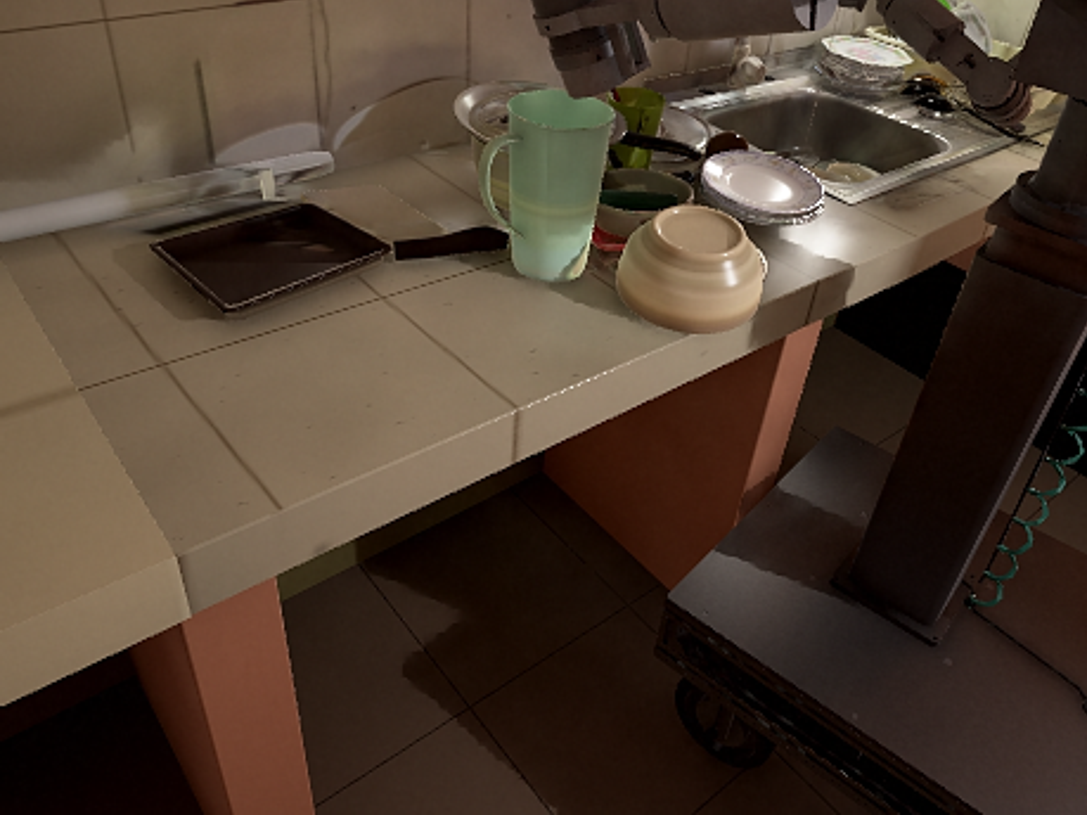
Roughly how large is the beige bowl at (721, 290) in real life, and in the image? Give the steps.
True size ≈ 18.1 cm
Edge pixels: (615, 270), (761, 270)
Size in the image = 761 − 615 = 146 px
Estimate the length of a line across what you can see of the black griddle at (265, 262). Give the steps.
True size ≈ 22.9 cm
Edge pixels: (189, 282), (374, 234)
Size in the image = √((374 − 189)² + (282 − 234)²) = 191 px
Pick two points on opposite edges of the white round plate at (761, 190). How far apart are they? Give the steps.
True size ≈ 19.1 cm
Edge pixels: (703, 167), (823, 197)
Size in the image = √((823 − 703)² + (197 − 167)²) = 124 px
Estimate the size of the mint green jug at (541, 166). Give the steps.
True size ≈ 23.0 cm
Edge pixels: (520, 272), (557, 90)
Size in the image = √((557 − 520)² + (272 − 90)²) = 186 px
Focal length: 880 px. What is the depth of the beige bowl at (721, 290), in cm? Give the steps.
Distance from the camera = focal length × true size / size in the image = 880 × 18.1 / 146 = 109.1 cm
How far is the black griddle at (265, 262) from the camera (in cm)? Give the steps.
Distance from the camera = focal length × true size / size in the image = 880 × 22.9 / 191 = 105.5 cm
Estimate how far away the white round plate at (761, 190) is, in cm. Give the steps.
Distance from the camera = focal length × true size / size in the image = 880 × 19.1 / 124 = 135.5 cm
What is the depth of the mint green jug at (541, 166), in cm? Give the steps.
Distance from the camera = focal length × true size / size in the image = 880 × 23.0 / 186 = 108.8 cm
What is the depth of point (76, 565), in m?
0.700
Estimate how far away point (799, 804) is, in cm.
151.1
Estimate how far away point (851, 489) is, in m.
1.539
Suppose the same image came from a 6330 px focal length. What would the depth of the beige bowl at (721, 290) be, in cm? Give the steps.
Distance from the camera = focal length × true size / size in the image = 6330 × 18.1 / 146 = 784.7 cm
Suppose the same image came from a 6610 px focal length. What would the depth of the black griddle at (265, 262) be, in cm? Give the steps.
Distance from the camera = focal length × true size / size in the image = 6610 × 22.9 / 191 = 792.5 cm
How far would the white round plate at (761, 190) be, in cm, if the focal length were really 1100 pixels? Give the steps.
Distance from the camera = focal length × true size / size in the image = 1100 × 19.1 / 124 = 169.4 cm
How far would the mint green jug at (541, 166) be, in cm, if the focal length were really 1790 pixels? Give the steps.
Distance from the camera = focal length × true size / size in the image = 1790 × 23.0 / 186 = 221.3 cm
